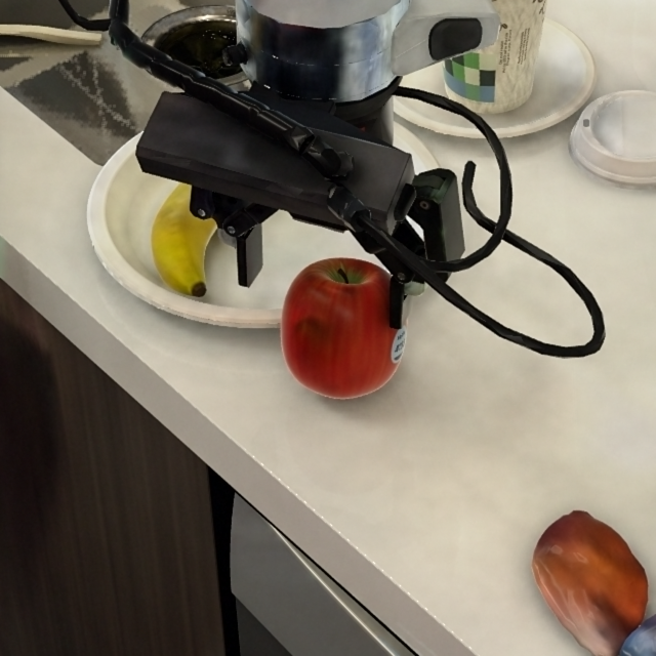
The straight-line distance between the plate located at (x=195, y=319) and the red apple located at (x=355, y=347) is 12 centimeters.
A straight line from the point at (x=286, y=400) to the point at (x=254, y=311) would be 6 centimeters long.
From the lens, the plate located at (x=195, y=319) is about 131 centimeters away.
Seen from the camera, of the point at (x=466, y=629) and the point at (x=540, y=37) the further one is the point at (x=540, y=37).
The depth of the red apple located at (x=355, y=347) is 123 centimeters.
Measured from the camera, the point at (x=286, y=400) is 128 centimeters away.
